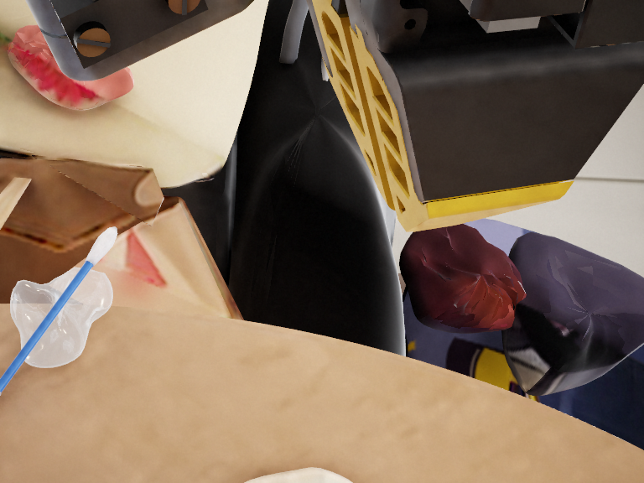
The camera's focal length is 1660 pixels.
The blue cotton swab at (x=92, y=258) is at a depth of 19.6 in.
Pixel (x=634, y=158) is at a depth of 73.6 in.
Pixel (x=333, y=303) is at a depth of 45.0 in.
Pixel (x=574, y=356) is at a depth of 50.5 in.
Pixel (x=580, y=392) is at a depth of 57.8 in.
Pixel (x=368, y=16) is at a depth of 12.5 in.
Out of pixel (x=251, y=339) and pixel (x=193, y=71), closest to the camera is pixel (x=251, y=339).
